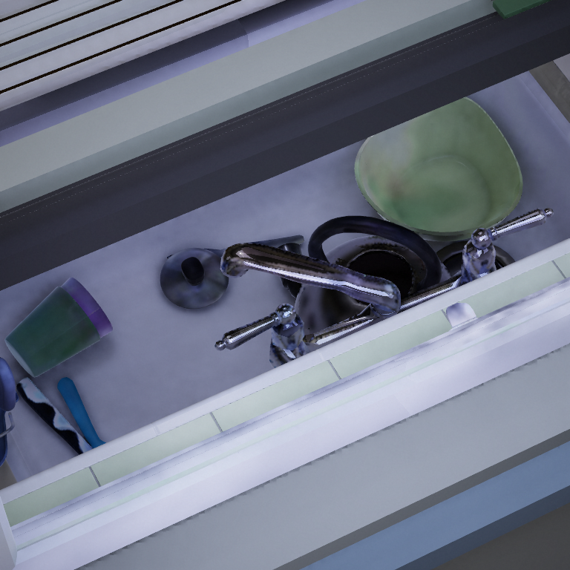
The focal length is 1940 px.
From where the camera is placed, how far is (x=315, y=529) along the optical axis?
1548 mm

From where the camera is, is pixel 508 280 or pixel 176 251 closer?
pixel 508 280

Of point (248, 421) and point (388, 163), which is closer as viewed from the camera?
point (248, 421)

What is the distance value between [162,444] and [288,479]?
107 millimetres

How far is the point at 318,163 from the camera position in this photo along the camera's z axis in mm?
2274

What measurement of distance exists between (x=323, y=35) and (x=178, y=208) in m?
0.15

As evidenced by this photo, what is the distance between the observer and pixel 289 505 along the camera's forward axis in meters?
1.56

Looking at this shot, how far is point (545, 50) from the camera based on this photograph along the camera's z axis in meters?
1.23

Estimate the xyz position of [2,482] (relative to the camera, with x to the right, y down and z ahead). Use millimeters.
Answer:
(-275, 193, 1884)

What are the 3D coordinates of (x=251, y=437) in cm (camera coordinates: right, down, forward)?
(-2.6, 12.1, 153.2)

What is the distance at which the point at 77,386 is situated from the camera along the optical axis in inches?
84.71

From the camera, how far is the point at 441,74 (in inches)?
47.21

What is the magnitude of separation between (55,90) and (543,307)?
52.6cm

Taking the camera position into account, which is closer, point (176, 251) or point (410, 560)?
point (410, 560)

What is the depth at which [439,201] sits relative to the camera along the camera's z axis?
2286 mm

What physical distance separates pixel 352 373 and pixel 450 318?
9.7cm

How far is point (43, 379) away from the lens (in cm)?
215.8
